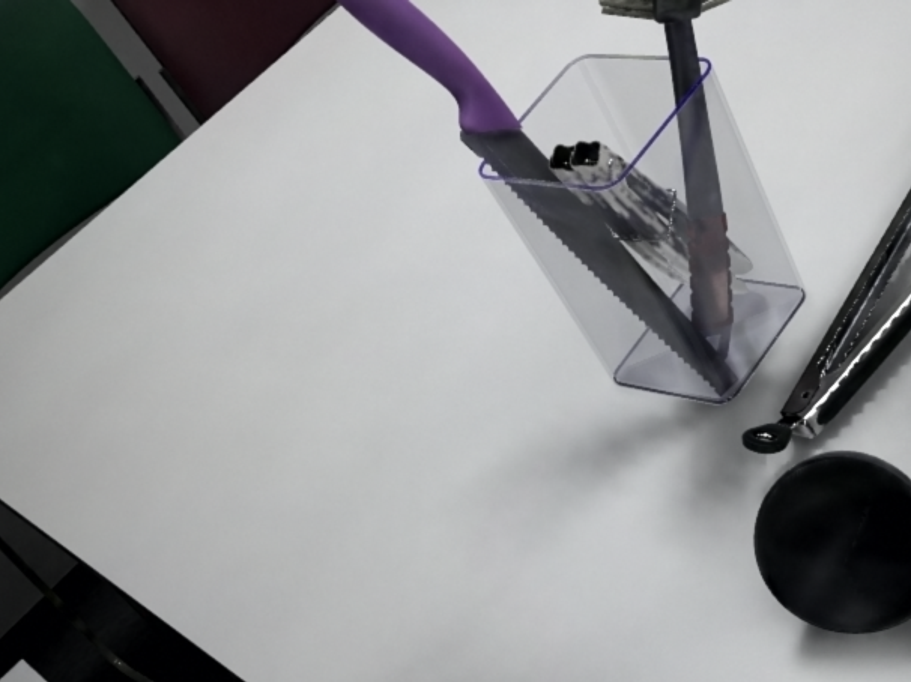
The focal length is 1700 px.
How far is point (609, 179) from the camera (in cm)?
84.9
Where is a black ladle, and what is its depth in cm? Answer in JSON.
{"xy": [871, 538], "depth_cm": 81.3}
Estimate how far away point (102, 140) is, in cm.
199.6
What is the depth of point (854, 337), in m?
0.94
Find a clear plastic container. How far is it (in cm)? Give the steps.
Position in the image: (653, 238)
Endpoints: (563, 69), (756, 369)
Size in pixels = sqrt((756 - 563)^2 + (369 - 69)^2) = 357 px
Actual size ≈ 20.0 cm
Depth = focal length * actual size / size in pixels = 1700 * 20.0 / 357 = 95.2 cm
